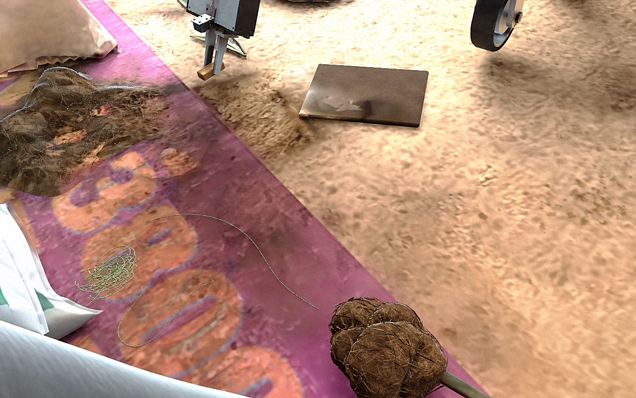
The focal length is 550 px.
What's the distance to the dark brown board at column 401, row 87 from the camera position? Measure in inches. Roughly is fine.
43 inches
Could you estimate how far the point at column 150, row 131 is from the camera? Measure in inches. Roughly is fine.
43 inches
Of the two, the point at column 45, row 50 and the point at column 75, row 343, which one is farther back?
the point at column 45, row 50
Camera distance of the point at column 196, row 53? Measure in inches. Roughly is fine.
50 inches
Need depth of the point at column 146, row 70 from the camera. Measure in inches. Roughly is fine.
49 inches
